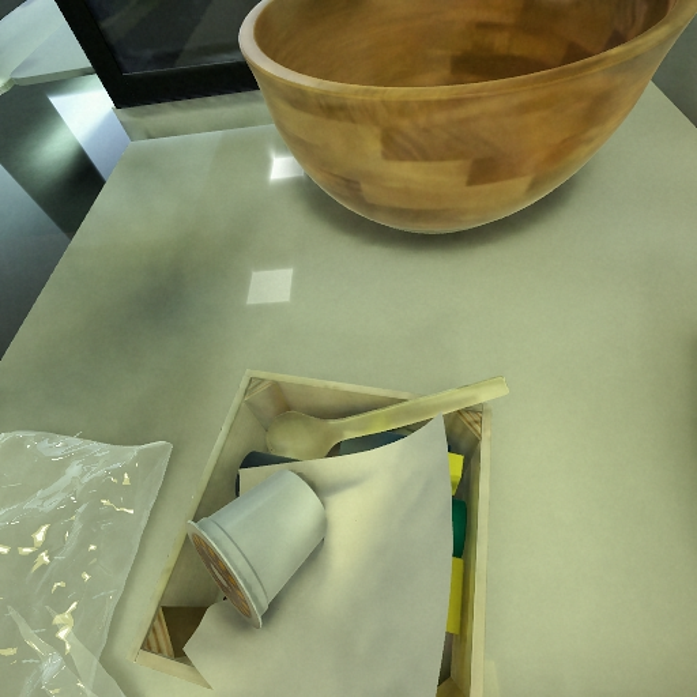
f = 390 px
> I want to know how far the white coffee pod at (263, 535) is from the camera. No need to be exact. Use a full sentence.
The white coffee pod at (263, 535) sits 15 centimeters from the camera.
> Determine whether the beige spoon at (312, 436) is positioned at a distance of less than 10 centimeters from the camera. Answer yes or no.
No.
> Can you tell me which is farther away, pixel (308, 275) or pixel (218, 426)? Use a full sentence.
Seen from the camera, of pixel (308, 275) and pixel (218, 426) the further one is pixel (308, 275).
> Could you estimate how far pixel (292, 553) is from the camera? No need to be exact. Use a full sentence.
The distance from the camera to pixel (292, 553) is 16 centimeters.
